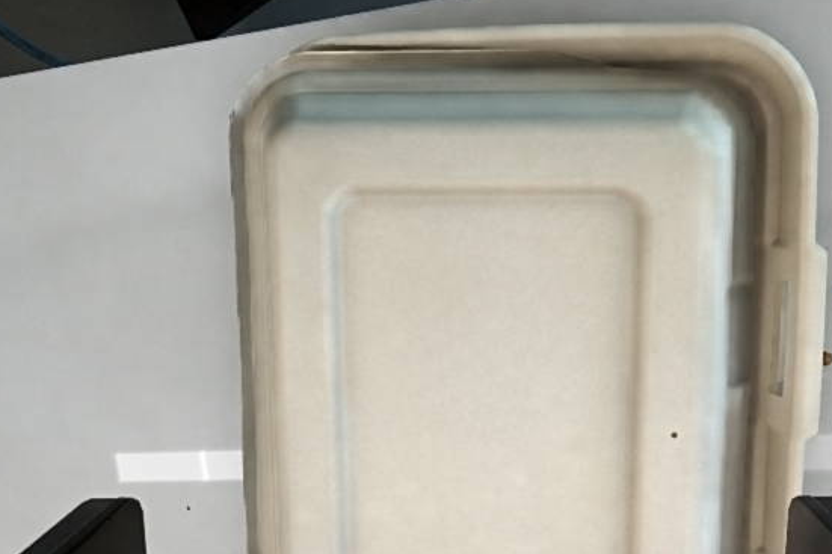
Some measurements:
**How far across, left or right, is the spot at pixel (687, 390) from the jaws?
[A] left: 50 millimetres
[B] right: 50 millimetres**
[B] right: 50 millimetres

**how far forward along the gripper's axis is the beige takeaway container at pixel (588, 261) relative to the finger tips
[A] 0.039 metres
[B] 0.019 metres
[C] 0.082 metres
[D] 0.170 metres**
[C] 0.082 metres

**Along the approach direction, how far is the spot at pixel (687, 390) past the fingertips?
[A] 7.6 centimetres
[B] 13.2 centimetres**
[A] 7.6 centimetres

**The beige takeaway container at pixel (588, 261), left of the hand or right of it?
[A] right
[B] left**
[A] right

